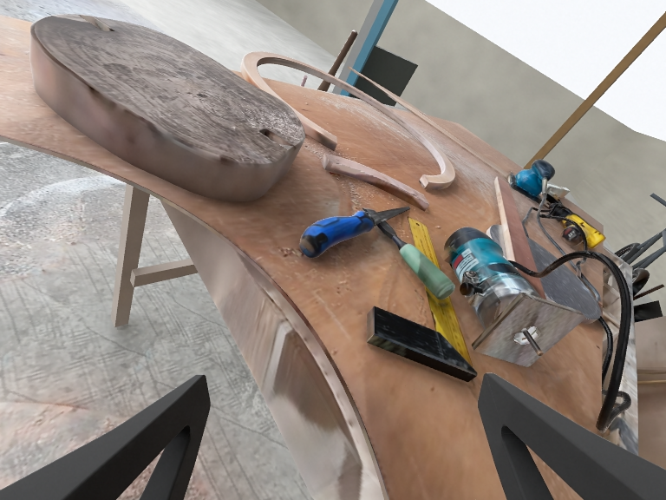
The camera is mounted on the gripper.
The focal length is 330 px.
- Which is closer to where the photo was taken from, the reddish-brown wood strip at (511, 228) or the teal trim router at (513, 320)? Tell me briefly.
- I'd say the teal trim router.
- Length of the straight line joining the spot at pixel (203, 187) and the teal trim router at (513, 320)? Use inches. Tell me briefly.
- Looks like 14.1 inches.
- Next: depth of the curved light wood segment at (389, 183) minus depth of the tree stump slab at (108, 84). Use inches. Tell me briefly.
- Around 10.9 inches deeper.
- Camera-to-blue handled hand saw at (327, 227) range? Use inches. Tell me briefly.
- Around 14.9 inches.
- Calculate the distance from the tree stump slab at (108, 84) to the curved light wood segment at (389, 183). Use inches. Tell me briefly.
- 16.9 inches
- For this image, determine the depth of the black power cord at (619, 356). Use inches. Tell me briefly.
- Estimated at 13.0 inches.
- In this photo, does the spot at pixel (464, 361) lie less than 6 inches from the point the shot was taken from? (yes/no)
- no
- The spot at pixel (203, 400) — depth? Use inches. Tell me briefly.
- About 4.1 inches from the camera.
